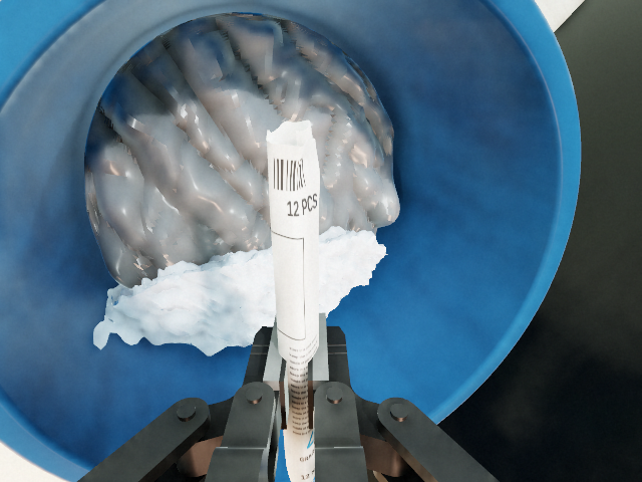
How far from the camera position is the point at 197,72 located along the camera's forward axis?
26.1 cm

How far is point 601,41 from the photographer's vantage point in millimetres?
454

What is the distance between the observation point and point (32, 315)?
199 millimetres

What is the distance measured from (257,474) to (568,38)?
586 millimetres

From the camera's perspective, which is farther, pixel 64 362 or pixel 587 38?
pixel 587 38

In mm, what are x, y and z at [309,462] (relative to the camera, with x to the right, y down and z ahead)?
(-4, 84, 156)

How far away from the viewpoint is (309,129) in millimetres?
113

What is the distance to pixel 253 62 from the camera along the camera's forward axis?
0.28 m

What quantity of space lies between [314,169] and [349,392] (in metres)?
0.07

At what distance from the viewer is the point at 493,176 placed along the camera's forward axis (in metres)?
0.26

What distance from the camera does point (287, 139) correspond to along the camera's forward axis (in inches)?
4.86

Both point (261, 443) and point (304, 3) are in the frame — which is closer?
point (261, 443)

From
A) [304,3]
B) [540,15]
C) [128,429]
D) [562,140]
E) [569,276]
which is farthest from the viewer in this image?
[569,276]

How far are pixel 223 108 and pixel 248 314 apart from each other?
0.15 m

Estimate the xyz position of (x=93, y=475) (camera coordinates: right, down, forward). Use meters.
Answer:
(-0.055, 0.056, 0.099)

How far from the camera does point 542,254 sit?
0.24 m

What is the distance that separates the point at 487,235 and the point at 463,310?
0.06m
